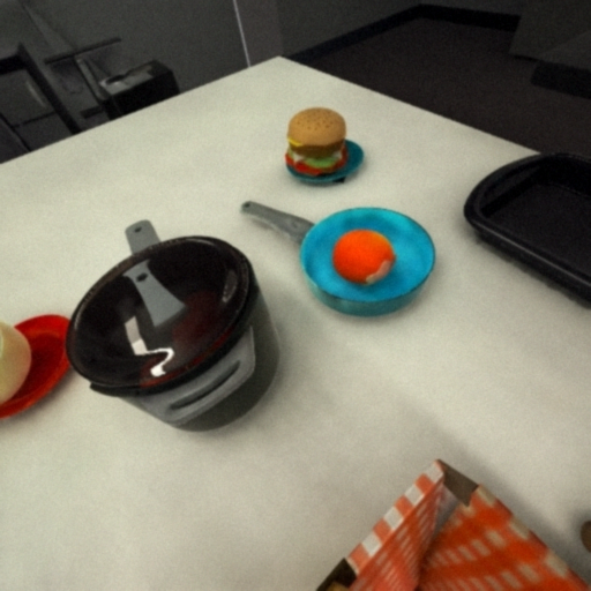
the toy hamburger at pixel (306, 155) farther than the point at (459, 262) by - 7.8 centimetres
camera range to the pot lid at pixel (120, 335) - 16.1 centimetres
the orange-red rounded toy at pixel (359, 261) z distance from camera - 24.8 centimetres
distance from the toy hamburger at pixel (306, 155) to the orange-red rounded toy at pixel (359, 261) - 18.1 centimetres
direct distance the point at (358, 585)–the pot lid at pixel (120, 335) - 14.7 centimetres
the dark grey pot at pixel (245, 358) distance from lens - 15.7 centimetres
